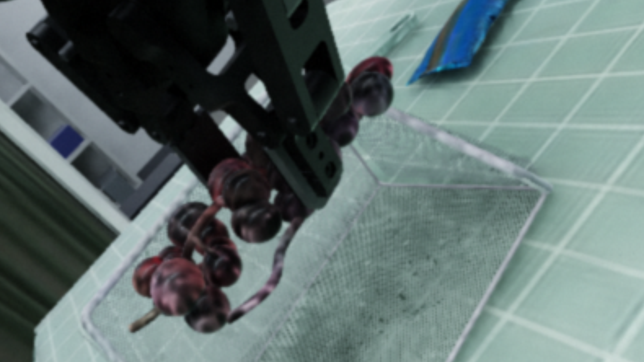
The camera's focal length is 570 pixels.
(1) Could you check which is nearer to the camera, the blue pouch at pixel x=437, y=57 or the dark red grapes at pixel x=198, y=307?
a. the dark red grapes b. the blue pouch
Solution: a
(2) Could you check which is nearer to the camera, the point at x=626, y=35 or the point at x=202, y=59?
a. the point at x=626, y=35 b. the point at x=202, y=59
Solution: b
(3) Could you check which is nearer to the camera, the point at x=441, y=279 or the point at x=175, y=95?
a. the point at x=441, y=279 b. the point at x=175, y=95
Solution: b
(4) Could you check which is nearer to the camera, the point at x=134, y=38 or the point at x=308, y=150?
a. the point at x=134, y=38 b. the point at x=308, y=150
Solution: a
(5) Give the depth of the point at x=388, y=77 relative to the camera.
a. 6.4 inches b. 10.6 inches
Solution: b
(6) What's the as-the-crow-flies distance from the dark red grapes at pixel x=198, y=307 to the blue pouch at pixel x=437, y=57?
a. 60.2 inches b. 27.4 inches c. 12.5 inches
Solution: c
